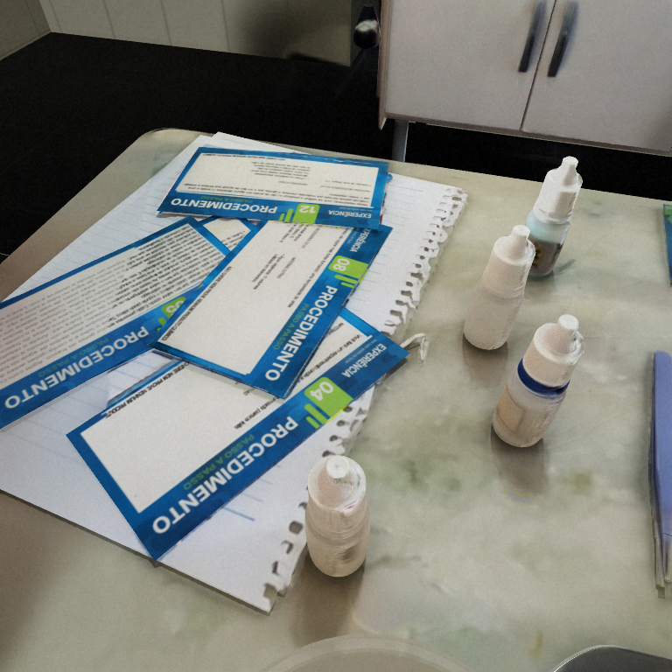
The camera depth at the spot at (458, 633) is seventeen centimetres.
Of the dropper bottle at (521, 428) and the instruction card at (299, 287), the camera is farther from the instruction card.
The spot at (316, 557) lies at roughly seventeen centimetres from the camera.
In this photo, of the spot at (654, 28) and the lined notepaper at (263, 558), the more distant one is the spot at (654, 28).
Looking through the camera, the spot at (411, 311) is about twenty-seven centimetres away.
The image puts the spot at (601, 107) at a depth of one hundred thirty-four centimetres.
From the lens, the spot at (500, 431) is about twenty-two centimetres away.
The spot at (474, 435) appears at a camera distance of twenty-two centimetres.
